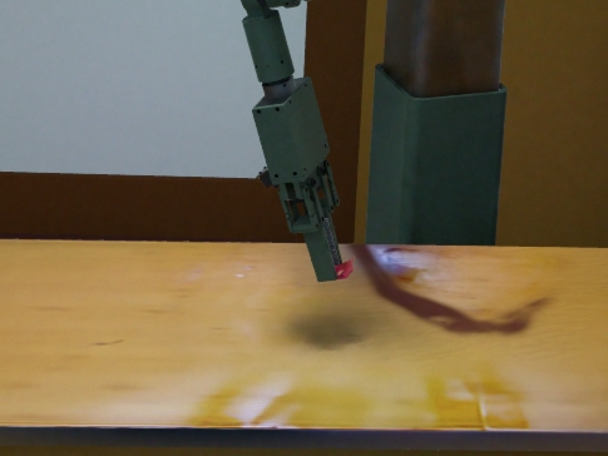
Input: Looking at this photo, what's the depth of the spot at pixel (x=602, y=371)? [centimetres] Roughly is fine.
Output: 326
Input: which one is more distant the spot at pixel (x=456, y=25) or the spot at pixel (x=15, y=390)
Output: spot at pixel (x=456, y=25)
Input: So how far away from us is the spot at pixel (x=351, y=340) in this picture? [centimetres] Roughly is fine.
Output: 331
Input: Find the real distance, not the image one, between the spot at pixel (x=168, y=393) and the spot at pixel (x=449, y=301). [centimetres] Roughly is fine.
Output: 43
